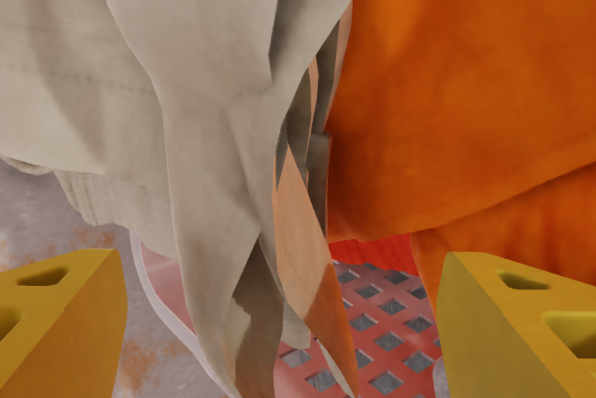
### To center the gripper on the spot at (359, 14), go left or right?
Right.

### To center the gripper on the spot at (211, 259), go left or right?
Left.

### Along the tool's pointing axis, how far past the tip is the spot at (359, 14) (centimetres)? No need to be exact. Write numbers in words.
Four centimetres.

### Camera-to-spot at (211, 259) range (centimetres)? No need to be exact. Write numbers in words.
Ten centimetres.

